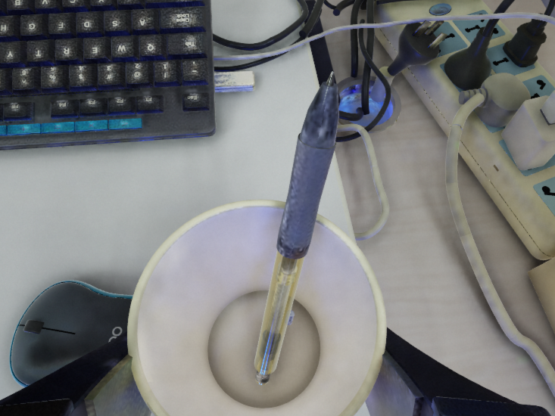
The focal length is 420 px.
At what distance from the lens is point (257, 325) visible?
19.7cm

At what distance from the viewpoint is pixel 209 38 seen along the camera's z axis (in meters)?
0.291

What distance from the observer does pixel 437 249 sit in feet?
1.056

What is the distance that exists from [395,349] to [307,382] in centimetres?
7.5

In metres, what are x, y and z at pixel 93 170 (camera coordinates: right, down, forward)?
(-0.125, -0.025, 0.286)

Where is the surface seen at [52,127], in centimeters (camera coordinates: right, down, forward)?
(-14.9, -5.3, 27.8)

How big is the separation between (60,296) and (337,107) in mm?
186

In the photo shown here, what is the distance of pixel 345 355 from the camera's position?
15.0 centimetres

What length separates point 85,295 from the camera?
219mm

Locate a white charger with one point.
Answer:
(528,144)

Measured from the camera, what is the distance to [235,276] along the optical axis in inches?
7.21

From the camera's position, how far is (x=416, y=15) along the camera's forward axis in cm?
38.1

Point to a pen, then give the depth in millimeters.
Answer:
[282,280], 144 millimeters

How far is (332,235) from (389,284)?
0.188m

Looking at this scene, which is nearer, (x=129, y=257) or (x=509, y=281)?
(x=129, y=257)

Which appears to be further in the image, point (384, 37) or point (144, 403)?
point (384, 37)

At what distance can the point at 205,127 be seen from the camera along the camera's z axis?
28.4cm

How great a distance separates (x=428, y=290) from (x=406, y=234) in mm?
46

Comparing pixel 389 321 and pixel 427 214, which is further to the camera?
pixel 427 214

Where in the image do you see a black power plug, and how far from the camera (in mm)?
(421, 51), 334 mm
